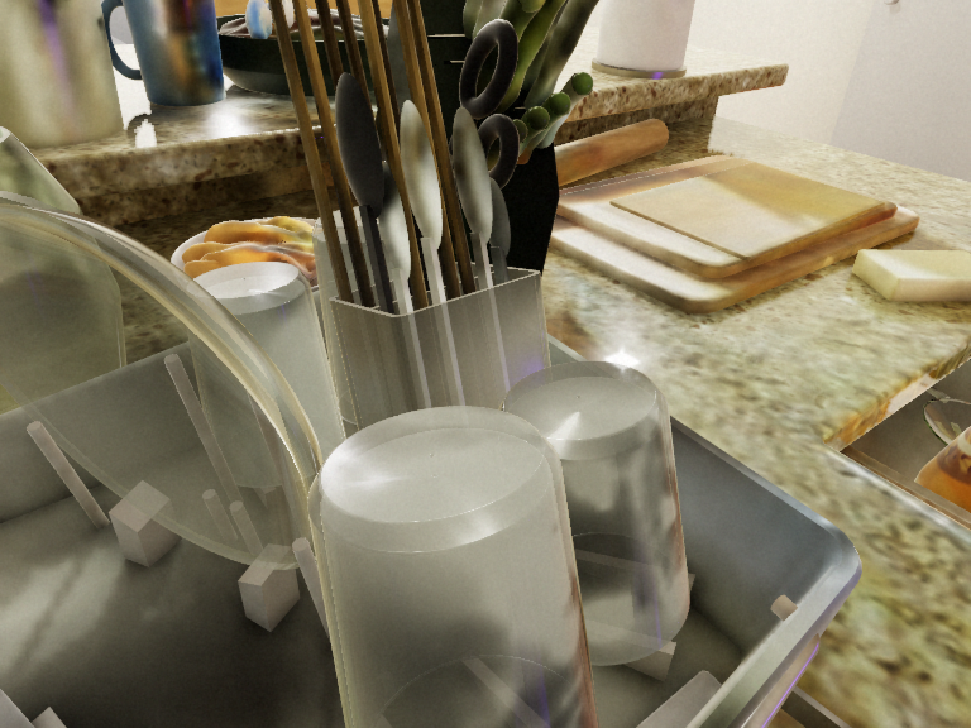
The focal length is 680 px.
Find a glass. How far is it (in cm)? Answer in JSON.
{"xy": [484, 618], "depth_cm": 17.4}
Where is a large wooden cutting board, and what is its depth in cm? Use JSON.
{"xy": [793, 266], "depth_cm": 66.2}
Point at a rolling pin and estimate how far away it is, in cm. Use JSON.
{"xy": [583, 162], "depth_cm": 86.5}
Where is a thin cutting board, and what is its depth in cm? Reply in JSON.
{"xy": [738, 195], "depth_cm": 77.7}
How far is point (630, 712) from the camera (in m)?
0.268
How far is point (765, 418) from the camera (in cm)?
47.6
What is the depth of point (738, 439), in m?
0.456
